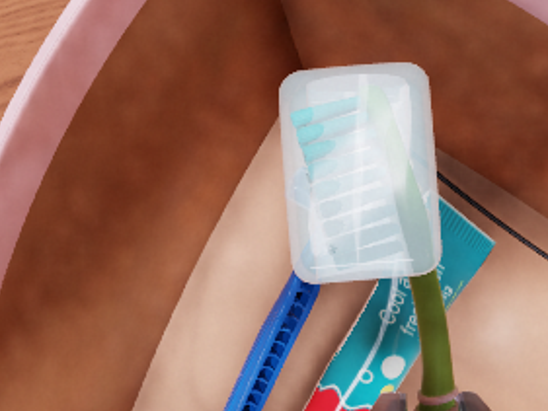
By my estimate, the blue razor at (268, 365) is 13.7 centimeters from the camera.
Of the spot at (506, 162) and the spot at (322, 314), the camera is farther from the spot at (322, 314).
Of the pair the spot at (73, 172) and the spot at (469, 261), the one farther out is the spot at (469, 261).
The spot at (287, 261) sits 14.9 centimeters from the camera.
From where the picture was taken, the spot at (248, 339) is about 14.9 centimeters away.
The 3D distance between the spot at (506, 162) and the blue razor at (268, 365) comes to 9.2 centimeters.
From the lens, the spot at (287, 402) is about 14.4 centimeters away.
The distance separating the spot at (469, 261) and the spot at (287, 261) is roughly 5.7 centimeters.
